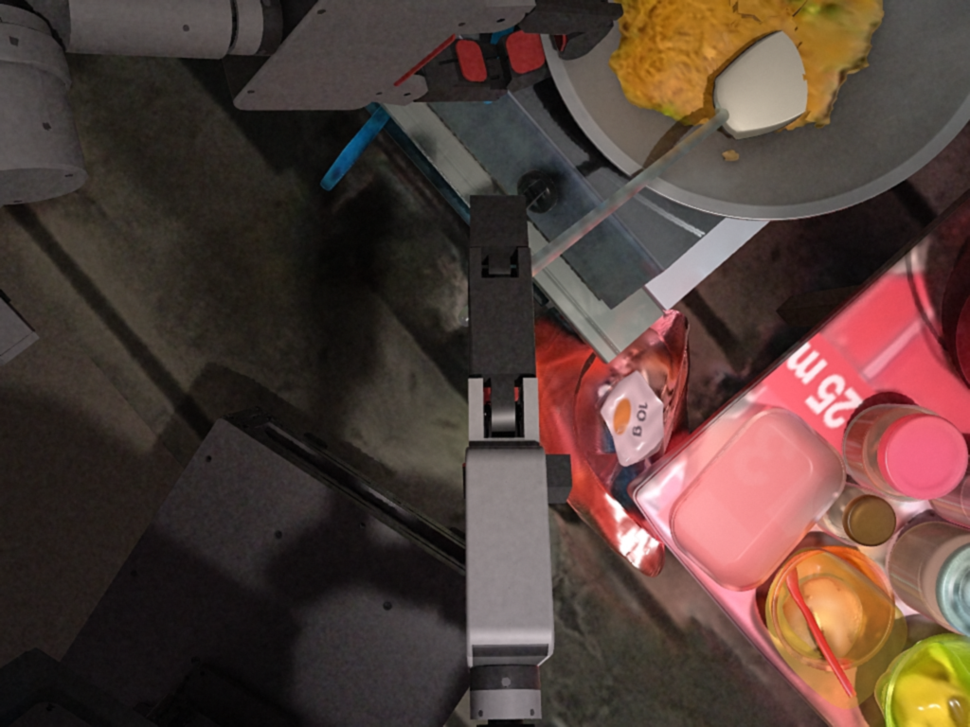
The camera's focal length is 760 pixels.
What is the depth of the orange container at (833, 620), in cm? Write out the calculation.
Physical span: about 12.5 cm
Edges: (793, 670), (869, 578)
Span in pixels = sqrt((869 - 793)^2 + (670 - 578)^2) = 119 px
Distance from the camera = focal length * physical span / span in pixels = 760 * 12.5 / 119 = 79.8 cm
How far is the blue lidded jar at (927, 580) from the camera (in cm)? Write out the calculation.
Physical span: about 10.2 cm
Edges: (925, 616), (931, 521)
Span in pixels = sqrt((931 - 925)^2 + (616 - 521)^2) = 95 px
Distance from the camera = focal length * physical span / span in pixels = 760 * 10.2 / 95 = 81.6 cm
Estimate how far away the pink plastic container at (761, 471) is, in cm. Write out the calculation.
Physical span: about 19.0 cm
Edges: (697, 566), (816, 431)
Span in pixels = sqrt((816 - 697)^2 + (566 - 431)^2) = 180 px
Distance from the camera = focal length * physical span / span in pixels = 760 * 19.0 / 180 = 80.2 cm
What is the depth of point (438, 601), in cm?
109.4
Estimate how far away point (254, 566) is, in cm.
109.4
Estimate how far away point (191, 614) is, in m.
1.10
